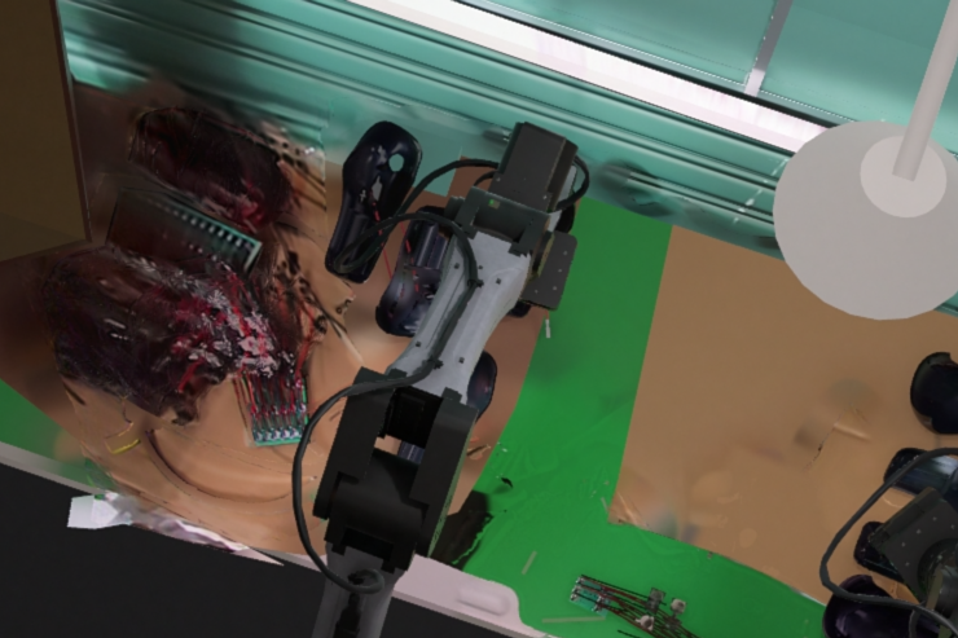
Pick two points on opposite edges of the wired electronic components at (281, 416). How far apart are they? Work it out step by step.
Physical span ≈ 6.6 cm
Edge pixels: (272, 376), (289, 445)
Span in the image = √((289 − 272)² + (445 − 376)²) = 71 px
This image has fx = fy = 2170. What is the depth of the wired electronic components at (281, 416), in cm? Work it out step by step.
Distance from the camera = focal length × physical span ÷ span in the image = 2170 × 6.6 ÷ 71 = 201.7 cm
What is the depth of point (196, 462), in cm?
193.1
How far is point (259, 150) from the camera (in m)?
2.02
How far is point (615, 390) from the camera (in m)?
1.99
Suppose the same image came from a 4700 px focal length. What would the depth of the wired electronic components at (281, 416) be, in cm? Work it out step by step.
Distance from the camera = focal length × physical span ÷ span in the image = 4700 × 6.6 ÷ 71 = 436.9 cm
